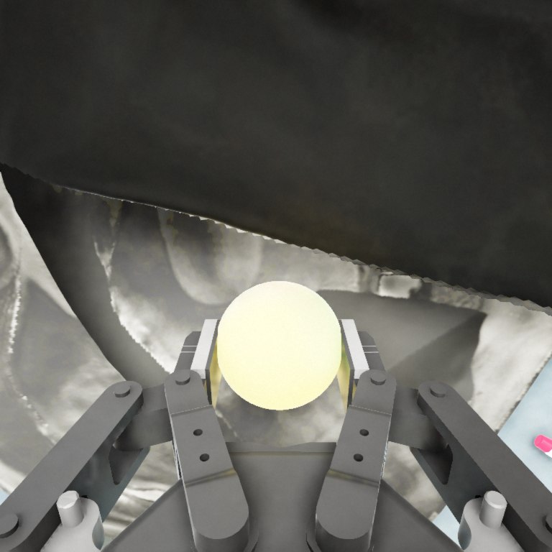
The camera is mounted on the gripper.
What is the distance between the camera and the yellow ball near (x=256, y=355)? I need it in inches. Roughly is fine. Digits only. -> 6
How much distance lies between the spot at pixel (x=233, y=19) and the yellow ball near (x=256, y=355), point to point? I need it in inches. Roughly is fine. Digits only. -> 4
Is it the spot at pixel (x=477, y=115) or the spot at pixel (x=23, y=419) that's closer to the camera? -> spot at pixel (x=477, y=115)
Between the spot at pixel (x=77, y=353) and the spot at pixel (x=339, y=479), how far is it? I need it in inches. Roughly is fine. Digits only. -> 7
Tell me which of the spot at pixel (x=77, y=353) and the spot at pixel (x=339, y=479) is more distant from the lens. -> spot at pixel (x=77, y=353)
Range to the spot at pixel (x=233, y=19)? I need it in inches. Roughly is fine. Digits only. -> 6
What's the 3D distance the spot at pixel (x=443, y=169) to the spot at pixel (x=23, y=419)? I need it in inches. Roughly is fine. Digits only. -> 9
